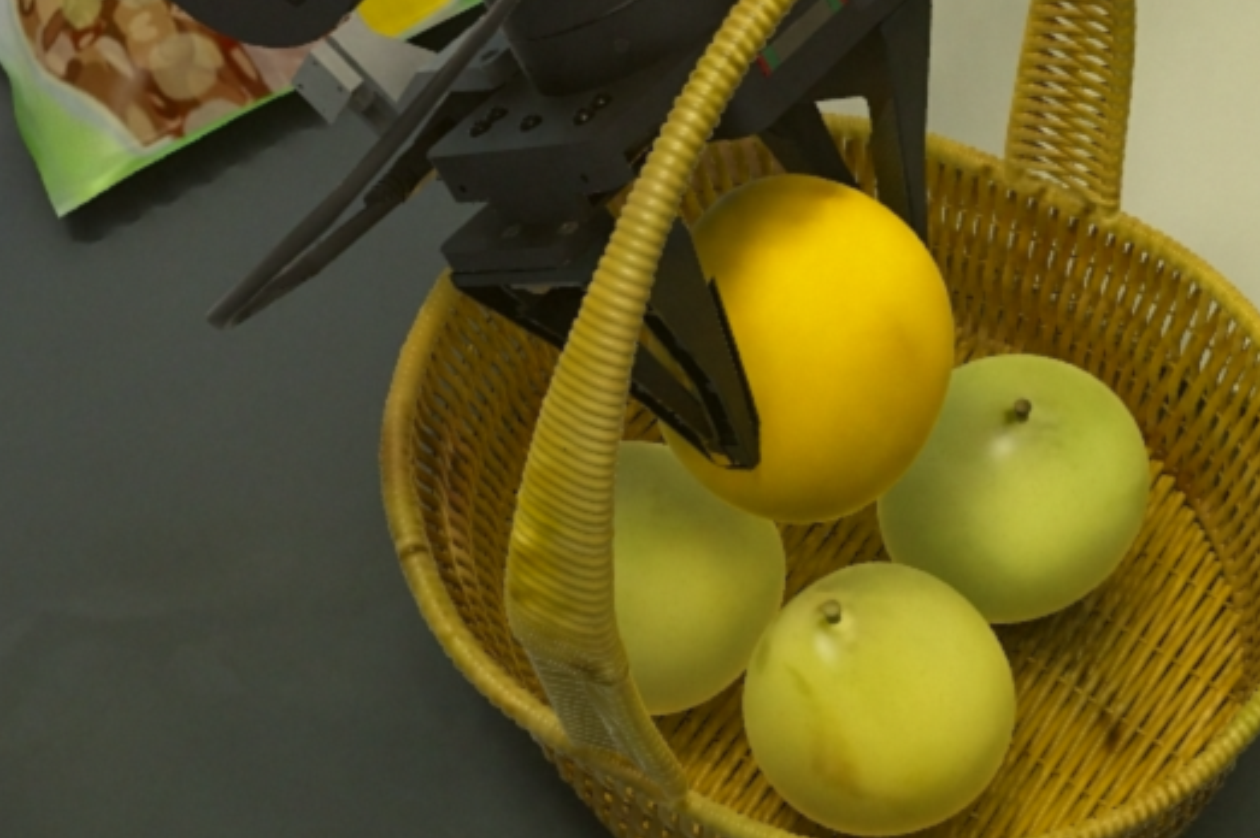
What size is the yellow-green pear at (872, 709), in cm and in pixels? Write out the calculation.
Real size: about 7.3 cm
Edges: (783, 799), (975, 607)
Size in the image = sqrt((975 - 783)^2 + (799 - 607)^2) = 272 px
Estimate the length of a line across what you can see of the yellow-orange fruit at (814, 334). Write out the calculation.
Real size: about 8.6 cm
Edges: (781, 522), (842, 183)
Size in the image = sqrt((842 - 781)^2 + (522 - 183)^2) = 344 px
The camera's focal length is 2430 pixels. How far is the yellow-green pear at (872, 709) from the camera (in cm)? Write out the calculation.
Distance from the camera = focal length * real size / size in the image = 2430 * 7.3 / 272 = 65.2 cm
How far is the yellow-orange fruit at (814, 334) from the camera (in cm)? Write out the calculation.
Distance from the camera = focal length * real size / size in the image = 2430 * 8.6 / 344 = 60.8 cm
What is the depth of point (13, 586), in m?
0.747
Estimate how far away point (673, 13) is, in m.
0.552
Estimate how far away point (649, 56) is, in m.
0.553
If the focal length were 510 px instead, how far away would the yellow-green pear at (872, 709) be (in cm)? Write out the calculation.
Distance from the camera = focal length * real size / size in the image = 510 * 7.3 / 272 = 13.7 cm
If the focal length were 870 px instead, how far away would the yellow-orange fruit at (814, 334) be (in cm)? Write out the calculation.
Distance from the camera = focal length * real size / size in the image = 870 * 8.6 / 344 = 21.8 cm
